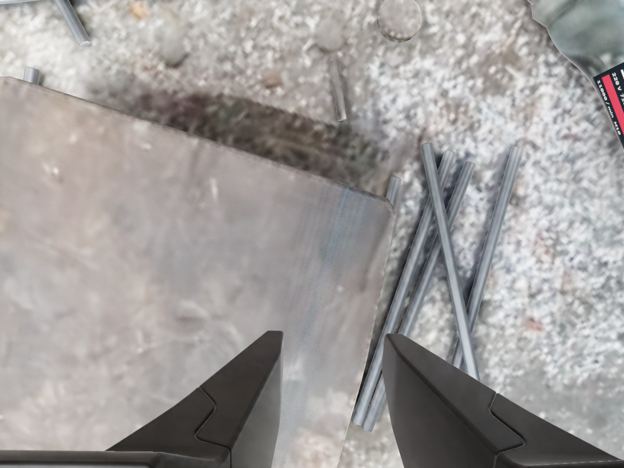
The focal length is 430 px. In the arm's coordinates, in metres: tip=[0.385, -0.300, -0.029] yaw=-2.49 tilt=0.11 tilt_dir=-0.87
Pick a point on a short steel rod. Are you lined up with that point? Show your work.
Short steel rod: pixel (474, 308)
Where the gripper would land: (323, 290)
Offset right in the picture ≈ 0.082 m
Offset up in the picture ≈ -0.026 m
Picture right, in the arm's axes = (cos(yaw), sin(yaw)) = (cos(-2.49), sin(-2.49)) = (-0.795, -0.606)
Picture up, in the arm's axes = (-sin(yaw), cos(yaw)) = (0.606, -0.795)
Move = offset right × picture right + offset up × picture up = 0.082 × (-0.795, -0.606) + (-0.026) × (0.606, -0.795) = (-0.081, -0.029) m
New position = tip + move = (0.385, -0.300) + (-0.081, -0.029) = (0.304, -0.329) m
Length of the move = √((-0.081)² + (-0.029)²) = 0.086 m
Lined up (within 0.02 m)? 0.086 ≥ 0.02, so no
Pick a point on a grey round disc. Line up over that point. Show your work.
Grey round disc: pixel (402, 12)
Where the gripper would land: (323, 290)
Offset right in the picture ≈ 0.041 m
Offset up in the picture ≈ 0.127 m
Picture right, in the arm's axes = (cos(yaw), sin(yaw)) = (cos(-2.49), sin(-2.49)) = (-0.795, -0.606)
Picture up, in the arm's axes = (-sin(yaw), cos(yaw)) = (0.606, -0.795)
Move = offset right × picture right + offset up × picture up = 0.041 × (-0.795, -0.606) + 0.127 × (0.606, -0.795) = (0.044, -0.126) m
New position = tip + move = (0.385, -0.300) + (0.044, -0.126) = (0.429, -0.426) m
Length of the move = √(0.044² + (-0.126)²) = 0.133 m
Lined up already (within 0.02 m)? 0.133 ≥ 0.02, so no
